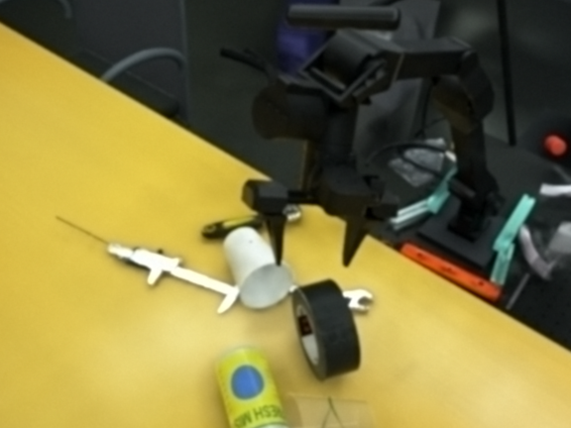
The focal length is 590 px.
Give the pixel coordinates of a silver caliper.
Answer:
[171, 265]

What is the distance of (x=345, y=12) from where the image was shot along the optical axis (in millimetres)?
880

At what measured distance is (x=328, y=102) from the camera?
0.637 m

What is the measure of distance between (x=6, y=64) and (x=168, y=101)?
1.547 feet

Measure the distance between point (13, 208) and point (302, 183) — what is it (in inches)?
23.35

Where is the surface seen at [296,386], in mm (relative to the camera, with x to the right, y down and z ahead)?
(16, 231, 788)

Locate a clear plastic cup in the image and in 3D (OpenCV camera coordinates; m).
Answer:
(311, 427), at (0.030, 0.241, 0.664)

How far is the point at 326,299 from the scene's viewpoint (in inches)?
28.91

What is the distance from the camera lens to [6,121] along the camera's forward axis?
1.210 meters

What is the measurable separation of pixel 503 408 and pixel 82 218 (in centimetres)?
72.0

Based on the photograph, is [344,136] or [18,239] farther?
[18,239]

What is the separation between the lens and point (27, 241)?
0.977 metres

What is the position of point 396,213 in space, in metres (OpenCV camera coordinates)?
(0.135, -0.001, 0.718)

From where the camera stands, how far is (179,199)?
104.5cm

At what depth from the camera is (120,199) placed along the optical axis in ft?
3.432

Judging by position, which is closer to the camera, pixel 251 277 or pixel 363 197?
pixel 363 197

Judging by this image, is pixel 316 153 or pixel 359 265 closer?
pixel 316 153

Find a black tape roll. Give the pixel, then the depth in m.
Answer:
[333, 336], 0.715 m

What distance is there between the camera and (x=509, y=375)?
797mm

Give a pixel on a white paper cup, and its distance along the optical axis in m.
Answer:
[255, 291], 0.896 m

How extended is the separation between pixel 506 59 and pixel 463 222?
395mm
